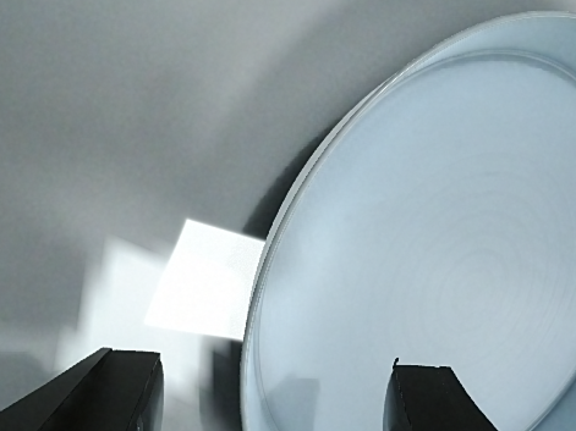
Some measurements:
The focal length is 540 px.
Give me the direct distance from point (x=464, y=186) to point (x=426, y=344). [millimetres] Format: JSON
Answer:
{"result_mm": 55}
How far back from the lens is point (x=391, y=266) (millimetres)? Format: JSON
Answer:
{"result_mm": 163}
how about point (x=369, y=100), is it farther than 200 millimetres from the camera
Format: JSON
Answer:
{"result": false}
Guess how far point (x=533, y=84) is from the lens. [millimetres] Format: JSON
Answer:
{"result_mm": 166}
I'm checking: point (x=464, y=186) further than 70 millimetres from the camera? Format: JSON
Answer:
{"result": true}
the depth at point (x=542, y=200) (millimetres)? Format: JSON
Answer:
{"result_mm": 182}
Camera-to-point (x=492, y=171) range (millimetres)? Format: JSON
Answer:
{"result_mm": 169}
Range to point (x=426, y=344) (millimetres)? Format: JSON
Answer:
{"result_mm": 179}
